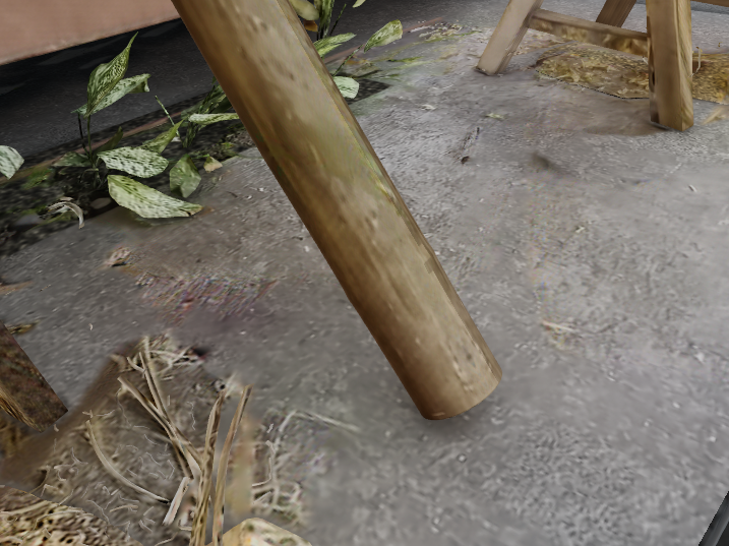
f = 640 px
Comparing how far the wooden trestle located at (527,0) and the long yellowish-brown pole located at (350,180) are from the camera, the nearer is the long yellowish-brown pole.
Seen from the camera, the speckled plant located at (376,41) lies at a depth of 1.21m.
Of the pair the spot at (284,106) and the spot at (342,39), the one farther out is the spot at (342,39).
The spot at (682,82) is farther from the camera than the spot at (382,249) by 0.51m.
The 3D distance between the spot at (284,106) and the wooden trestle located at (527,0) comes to 0.87m.
